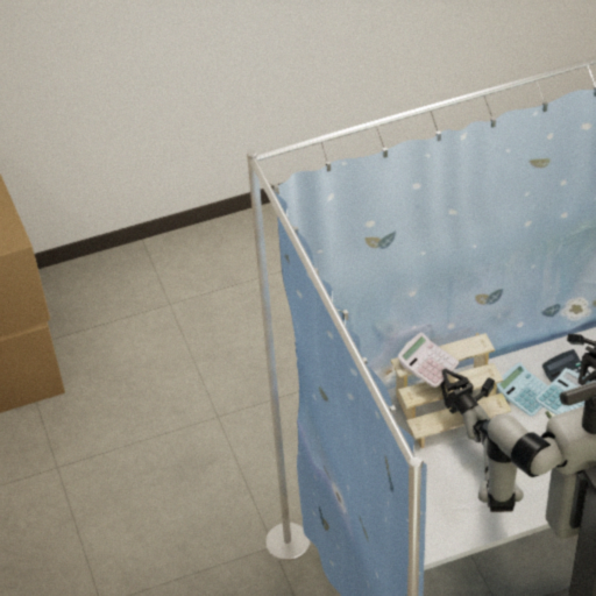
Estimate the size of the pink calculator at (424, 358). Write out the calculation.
Real size ≈ 13.1 cm
Opposite edges: (406, 344), (442, 372)
Size in pixels = sqrt((442 - 406)^2 + (372 - 344)^2) = 46 px
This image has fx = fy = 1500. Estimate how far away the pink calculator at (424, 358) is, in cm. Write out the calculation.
Distance = focal length * real size / size in pixels = 1500 * 13.1 / 46 = 427.2 cm
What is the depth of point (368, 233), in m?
4.052
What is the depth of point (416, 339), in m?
4.381
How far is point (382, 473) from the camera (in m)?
3.600
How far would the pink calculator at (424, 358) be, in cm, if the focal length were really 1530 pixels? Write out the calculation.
Distance = focal length * real size / size in pixels = 1530 * 13.1 / 46 = 435.7 cm
